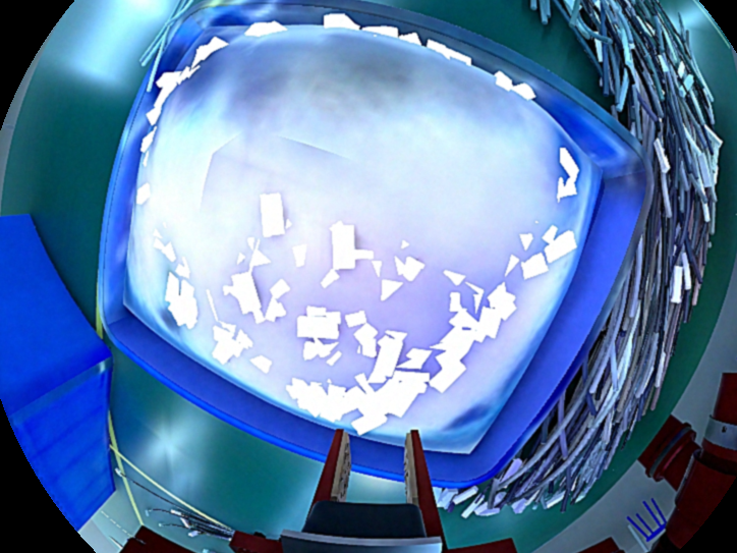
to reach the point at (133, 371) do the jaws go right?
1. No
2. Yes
1

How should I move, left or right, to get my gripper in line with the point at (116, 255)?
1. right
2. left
2

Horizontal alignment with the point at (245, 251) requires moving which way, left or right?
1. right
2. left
2

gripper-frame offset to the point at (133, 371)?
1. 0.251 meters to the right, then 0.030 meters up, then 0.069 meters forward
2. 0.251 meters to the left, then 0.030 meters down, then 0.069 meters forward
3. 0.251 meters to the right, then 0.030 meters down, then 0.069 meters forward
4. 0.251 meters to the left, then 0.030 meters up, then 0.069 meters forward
2

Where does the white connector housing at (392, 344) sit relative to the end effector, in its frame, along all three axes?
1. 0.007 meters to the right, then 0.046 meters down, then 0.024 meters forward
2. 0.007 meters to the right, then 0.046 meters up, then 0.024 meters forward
2

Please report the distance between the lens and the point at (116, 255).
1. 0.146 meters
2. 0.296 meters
1

